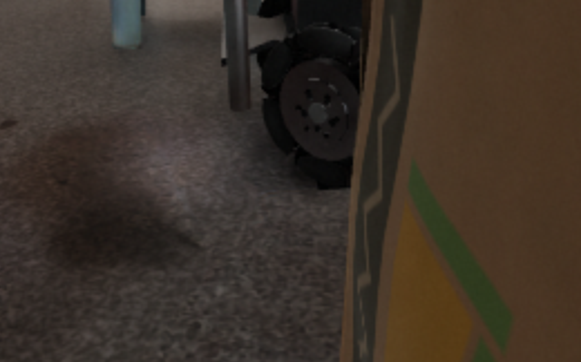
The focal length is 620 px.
> Compared with pixel 559,345, is pixel 184,155 closer to the camera? Return JSON.
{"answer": false}
> Work out how far pixel 30,222 is from the camera's viewpoint. (Unit: inches) Return JSON.
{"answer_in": 25.9}
> distance camera pixel 313,74
(Unit: inches) Return JSON.
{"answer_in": 25.7}
